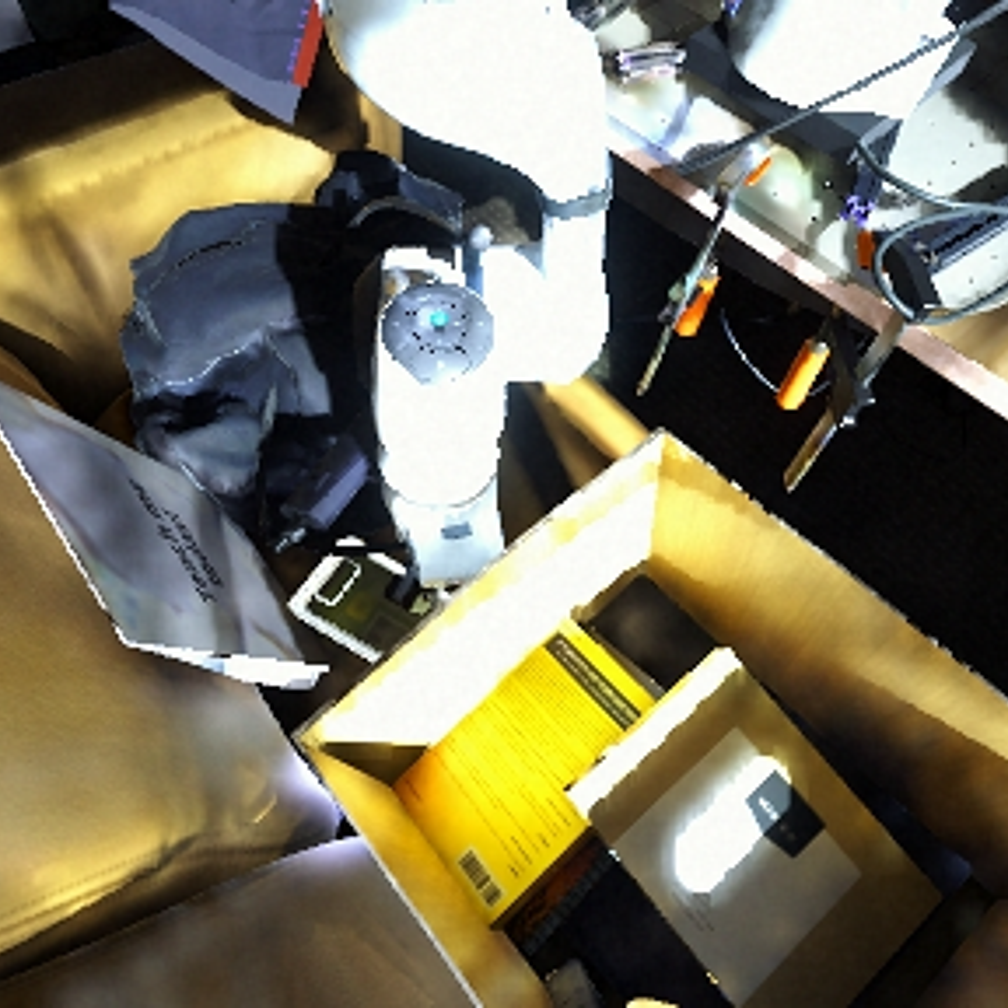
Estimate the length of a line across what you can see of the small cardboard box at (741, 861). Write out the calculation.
Actual span ≈ 16.1 cm
Edge pixels: (669, 924), (839, 777)
Apparent span = √((839 - 669)² + (924 - 777)²) = 225 px
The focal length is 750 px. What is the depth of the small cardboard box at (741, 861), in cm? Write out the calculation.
Depth = focal length × actual span / apparent span = 750 × 16.1 / 225 = 53.7 cm
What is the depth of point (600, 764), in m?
0.535
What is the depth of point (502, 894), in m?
0.557
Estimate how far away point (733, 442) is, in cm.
142.1
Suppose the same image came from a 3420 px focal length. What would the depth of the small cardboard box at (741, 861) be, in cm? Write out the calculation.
Depth = focal length × actual span / apparent span = 3420 × 16.1 / 225 = 244.7 cm
